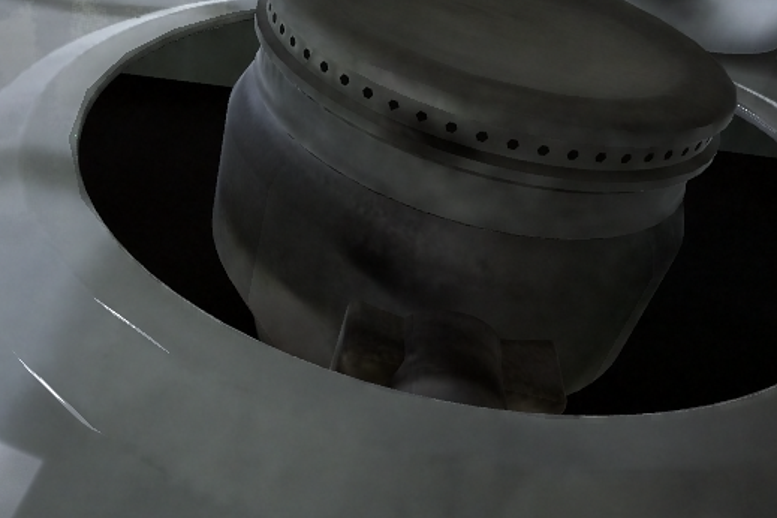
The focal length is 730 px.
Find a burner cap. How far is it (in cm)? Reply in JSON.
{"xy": [499, 108], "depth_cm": 6.8}
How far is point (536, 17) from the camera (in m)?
0.098
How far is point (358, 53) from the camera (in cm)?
7.2
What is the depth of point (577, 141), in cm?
6.9
